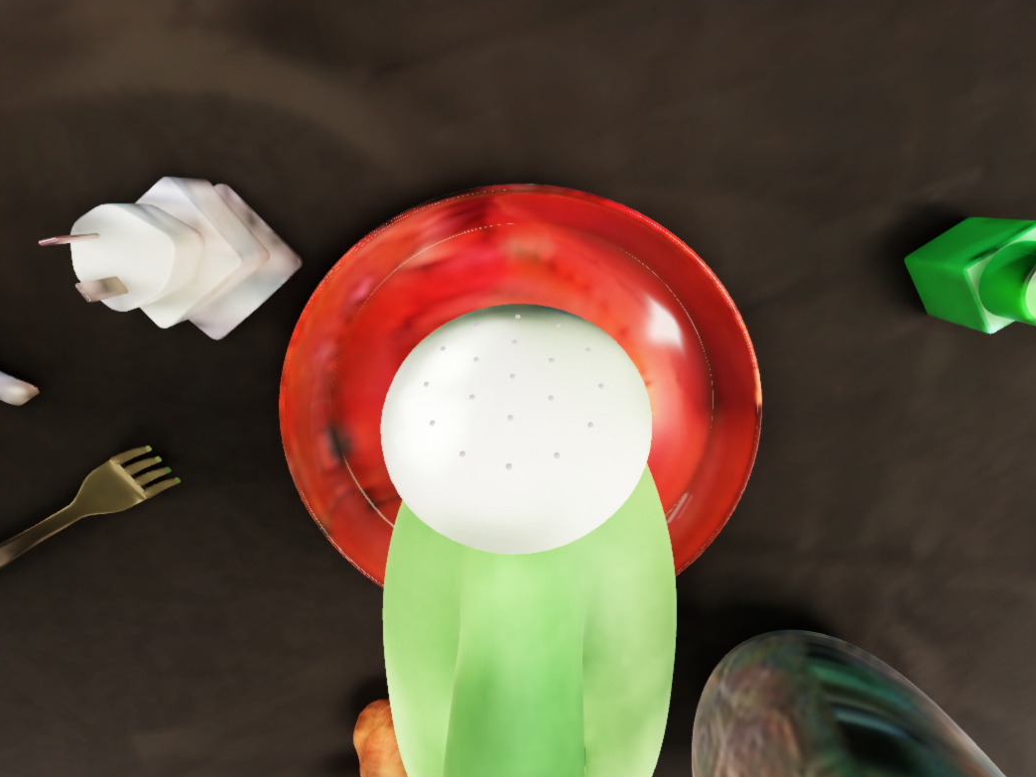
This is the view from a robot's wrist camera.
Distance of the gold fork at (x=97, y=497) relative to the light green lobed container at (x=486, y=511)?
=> 27.7 cm
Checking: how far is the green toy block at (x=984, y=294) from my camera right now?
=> 19.7 cm
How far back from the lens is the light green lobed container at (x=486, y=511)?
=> 6.3 cm
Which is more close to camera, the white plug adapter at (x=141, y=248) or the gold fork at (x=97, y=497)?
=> the white plug adapter
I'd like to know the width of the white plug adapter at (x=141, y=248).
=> 6.2 cm
